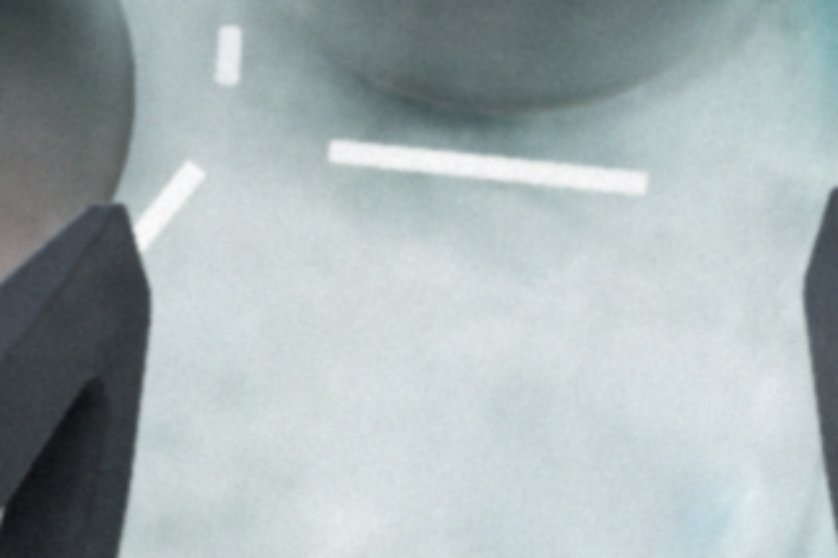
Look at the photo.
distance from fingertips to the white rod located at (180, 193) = 0.088 m
